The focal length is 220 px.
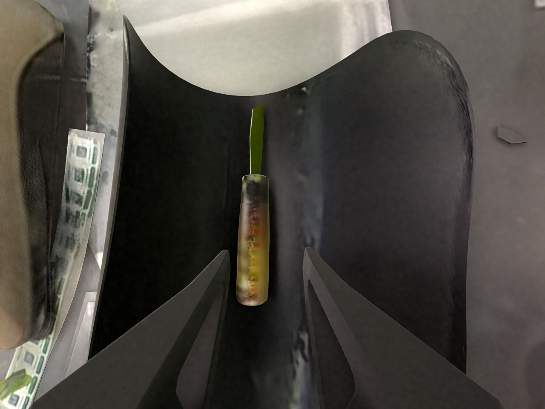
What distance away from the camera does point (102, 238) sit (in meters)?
0.221

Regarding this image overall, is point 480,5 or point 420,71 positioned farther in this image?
point 480,5

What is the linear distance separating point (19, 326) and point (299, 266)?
0.877ft

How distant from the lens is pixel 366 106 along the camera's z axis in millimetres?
143

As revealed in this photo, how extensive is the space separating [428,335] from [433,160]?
3.84 inches

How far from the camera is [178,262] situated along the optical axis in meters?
0.175

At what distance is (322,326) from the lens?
0.294ft

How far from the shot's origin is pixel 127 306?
136mm

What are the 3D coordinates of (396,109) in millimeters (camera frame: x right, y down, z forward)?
(72, -55, 130)

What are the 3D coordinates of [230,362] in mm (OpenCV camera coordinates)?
(-36, 137, 192)

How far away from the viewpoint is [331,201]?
6.52 inches

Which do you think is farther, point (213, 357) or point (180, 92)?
point (180, 92)

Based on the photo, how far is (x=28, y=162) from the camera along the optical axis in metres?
0.213

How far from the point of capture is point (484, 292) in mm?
179

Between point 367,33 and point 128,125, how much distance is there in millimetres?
208

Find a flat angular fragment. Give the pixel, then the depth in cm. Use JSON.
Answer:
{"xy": [513, 138], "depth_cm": 17.9}

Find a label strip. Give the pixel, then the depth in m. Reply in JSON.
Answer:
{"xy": [81, 194], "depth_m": 0.223}

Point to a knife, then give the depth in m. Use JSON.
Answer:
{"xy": [254, 196], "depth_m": 0.175}

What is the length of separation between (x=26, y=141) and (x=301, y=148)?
10.23 inches

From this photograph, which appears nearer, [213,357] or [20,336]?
[213,357]
